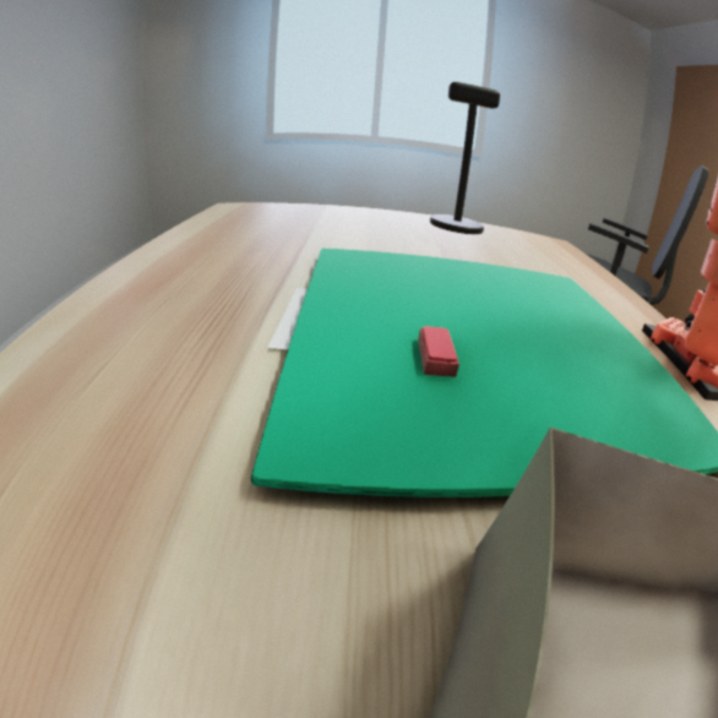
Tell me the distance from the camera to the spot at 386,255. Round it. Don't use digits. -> thirty-two centimetres
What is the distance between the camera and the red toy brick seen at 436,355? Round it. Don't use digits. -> seventeen centimetres
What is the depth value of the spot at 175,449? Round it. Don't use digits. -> thirteen centimetres
